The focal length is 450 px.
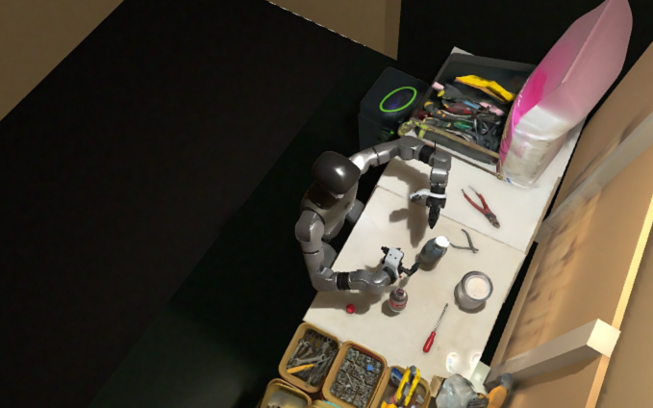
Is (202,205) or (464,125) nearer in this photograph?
(464,125)

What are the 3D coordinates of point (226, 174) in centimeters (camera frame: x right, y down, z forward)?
(-61.1, -18.0, 278.5)

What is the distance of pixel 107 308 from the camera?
2.529m

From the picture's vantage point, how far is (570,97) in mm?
1295

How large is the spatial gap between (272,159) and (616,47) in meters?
1.885

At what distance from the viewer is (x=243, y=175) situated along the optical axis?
277.1cm

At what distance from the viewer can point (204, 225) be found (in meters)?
2.667

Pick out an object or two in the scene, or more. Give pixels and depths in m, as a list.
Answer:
- pink white sack [528,138]: 1.515 m
- red handled pliers [488,213]: 1.762 m
- orange drill [491,405]: 1.243 m
- yellow tub [301,330]: 1.640 m

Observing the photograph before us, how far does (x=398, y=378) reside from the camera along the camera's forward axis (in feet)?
4.887

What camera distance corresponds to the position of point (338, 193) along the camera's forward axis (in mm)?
1329

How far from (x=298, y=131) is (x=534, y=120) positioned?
166.3 cm

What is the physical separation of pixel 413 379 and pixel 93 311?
189.5 centimetres

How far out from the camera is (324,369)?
1.609 meters

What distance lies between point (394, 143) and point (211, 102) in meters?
1.816

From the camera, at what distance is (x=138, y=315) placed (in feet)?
8.194

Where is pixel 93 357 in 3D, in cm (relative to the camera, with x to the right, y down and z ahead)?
(-123.9, 81.7, 243.1)

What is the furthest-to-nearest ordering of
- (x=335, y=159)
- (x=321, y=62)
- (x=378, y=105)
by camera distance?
1. (x=321, y=62)
2. (x=378, y=105)
3. (x=335, y=159)

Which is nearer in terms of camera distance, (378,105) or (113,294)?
(378,105)
